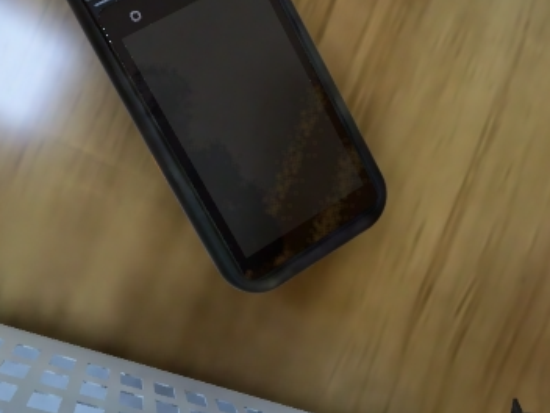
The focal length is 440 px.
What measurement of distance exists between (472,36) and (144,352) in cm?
20.3

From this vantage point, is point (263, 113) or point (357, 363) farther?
point (357, 363)

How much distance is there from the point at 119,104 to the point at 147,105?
30mm

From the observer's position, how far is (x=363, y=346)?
21.7 cm

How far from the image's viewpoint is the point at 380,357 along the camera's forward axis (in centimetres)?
22.0

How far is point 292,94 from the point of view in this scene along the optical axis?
0.157 metres

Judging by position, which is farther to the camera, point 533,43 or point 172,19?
point 533,43

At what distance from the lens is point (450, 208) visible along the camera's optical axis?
0.716 ft

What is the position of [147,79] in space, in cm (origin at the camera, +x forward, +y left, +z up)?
(14.2, 4.3, 4.3)

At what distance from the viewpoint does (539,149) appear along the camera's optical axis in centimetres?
22.8

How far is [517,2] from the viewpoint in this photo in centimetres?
21.1

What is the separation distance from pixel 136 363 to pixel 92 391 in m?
0.021

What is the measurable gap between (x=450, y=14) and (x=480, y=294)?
0.443 ft

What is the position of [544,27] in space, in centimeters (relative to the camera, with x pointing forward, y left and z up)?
(21.7, -13.0, 8.8)

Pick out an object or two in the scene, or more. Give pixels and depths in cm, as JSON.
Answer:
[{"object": "black handheld scanner", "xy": [225, 100], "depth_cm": 15.0}]

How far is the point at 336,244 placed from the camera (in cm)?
17.0

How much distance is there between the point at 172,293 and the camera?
0.610 ft

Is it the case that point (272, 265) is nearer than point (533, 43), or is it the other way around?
point (272, 265)
